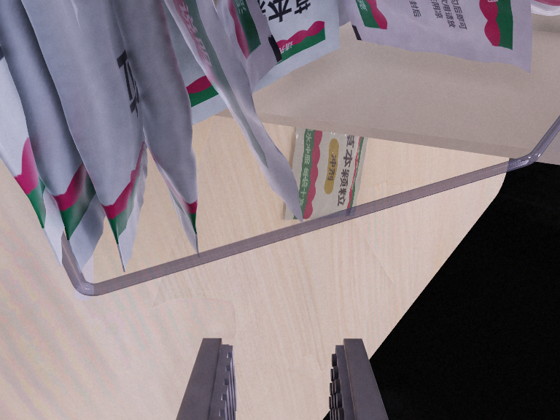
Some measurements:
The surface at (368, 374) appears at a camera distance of 108 millimeters.
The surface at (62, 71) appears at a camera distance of 51 millimeters.
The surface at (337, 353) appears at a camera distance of 115 millimeters.
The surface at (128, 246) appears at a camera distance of 74 millimeters.
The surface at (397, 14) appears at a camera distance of 140 millimeters.
